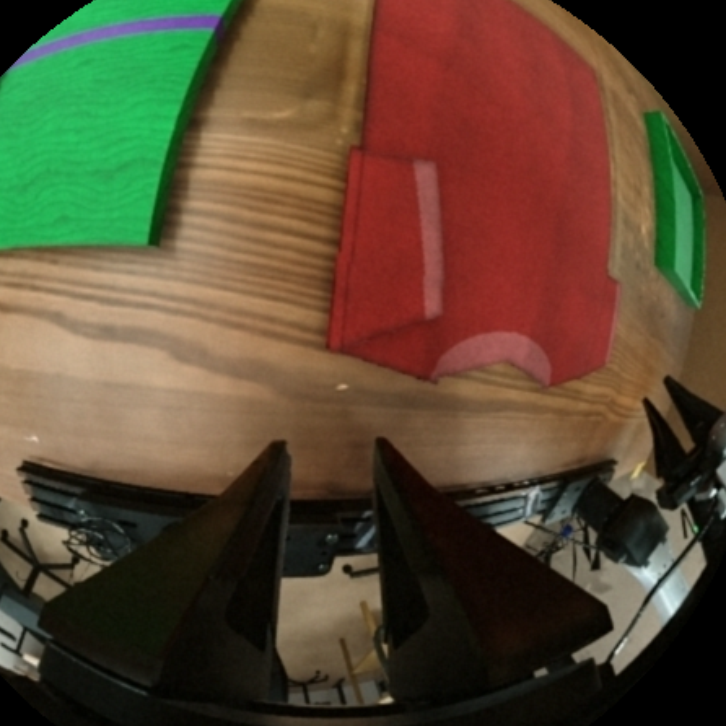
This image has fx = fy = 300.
Operator: Which one's closer to the fingers, the point at column 52, row 363 or the point at column 144, row 347? Return JSON.
Robot: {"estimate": "point at column 144, row 347"}
Operator: What's the offset between my fingertips and the point at column 82, row 505, per axis of my own frame (inches)? Roughly is fine. Return JSON. Use signs: + is left and up and forward.
Robot: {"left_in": 7, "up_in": -3, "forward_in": 1}
